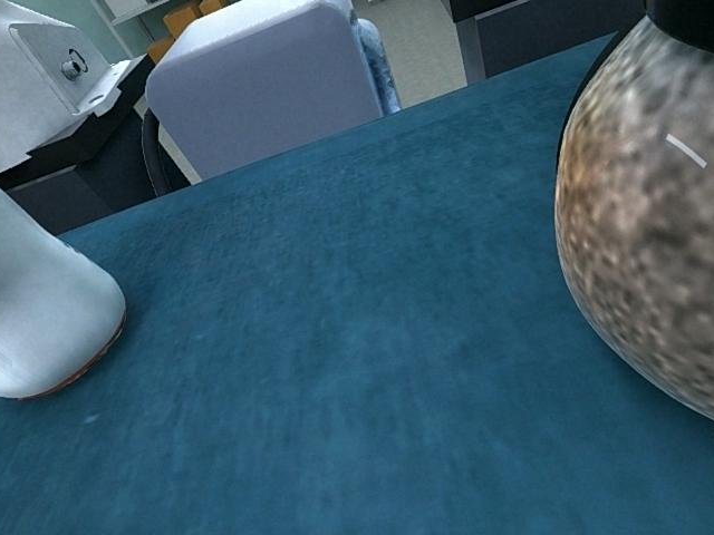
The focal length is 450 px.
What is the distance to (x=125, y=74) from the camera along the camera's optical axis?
498 mm

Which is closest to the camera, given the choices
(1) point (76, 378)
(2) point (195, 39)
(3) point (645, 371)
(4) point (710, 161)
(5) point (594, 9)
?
(4) point (710, 161)

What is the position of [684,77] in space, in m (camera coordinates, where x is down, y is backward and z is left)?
(-0.028, -0.063, -0.048)

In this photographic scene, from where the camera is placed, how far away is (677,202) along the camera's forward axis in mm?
63

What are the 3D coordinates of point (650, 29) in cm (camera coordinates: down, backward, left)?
(-4.0, -7.3, -5.0)

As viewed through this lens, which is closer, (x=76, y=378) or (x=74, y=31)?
(x=76, y=378)

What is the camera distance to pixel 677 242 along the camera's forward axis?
0.209 feet

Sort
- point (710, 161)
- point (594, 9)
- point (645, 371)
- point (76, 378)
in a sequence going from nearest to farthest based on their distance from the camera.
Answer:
point (710, 161) → point (645, 371) → point (76, 378) → point (594, 9)

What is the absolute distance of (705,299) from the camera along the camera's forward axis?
6.3 centimetres

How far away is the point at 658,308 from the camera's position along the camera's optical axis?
7.0cm

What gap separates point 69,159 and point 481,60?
14.40 inches

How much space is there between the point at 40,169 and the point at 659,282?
0.490 metres

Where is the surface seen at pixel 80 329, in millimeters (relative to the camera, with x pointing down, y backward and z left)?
(24, -181, 108)

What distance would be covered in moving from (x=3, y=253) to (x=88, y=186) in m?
0.290

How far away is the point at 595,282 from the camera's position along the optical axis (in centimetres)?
8.3

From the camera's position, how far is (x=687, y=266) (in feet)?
0.208

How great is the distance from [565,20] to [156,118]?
1.232ft

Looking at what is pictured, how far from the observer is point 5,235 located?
0.164 m

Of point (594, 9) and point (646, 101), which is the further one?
point (594, 9)

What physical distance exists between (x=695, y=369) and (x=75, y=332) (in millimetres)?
198

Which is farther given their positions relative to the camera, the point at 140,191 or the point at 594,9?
the point at 140,191

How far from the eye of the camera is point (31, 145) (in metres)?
0.406
